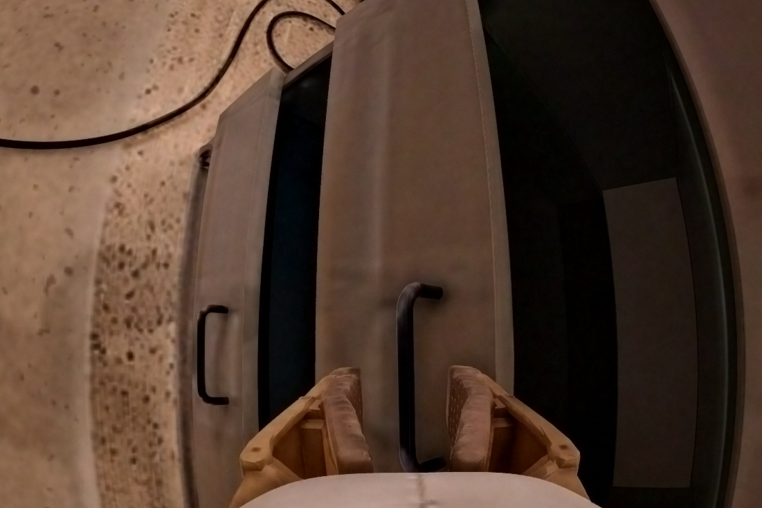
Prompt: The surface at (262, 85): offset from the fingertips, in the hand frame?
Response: left: 159 millimetres, up: 233 millimetres, forward: 258 millimetres

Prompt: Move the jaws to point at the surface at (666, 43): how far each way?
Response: right: 240 millimetres, up: 247 millimetres

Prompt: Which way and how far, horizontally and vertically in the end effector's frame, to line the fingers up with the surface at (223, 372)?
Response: left: 178 millimetres, down: 74 millimetres

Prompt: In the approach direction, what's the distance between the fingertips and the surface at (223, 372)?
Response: 172 millimetres

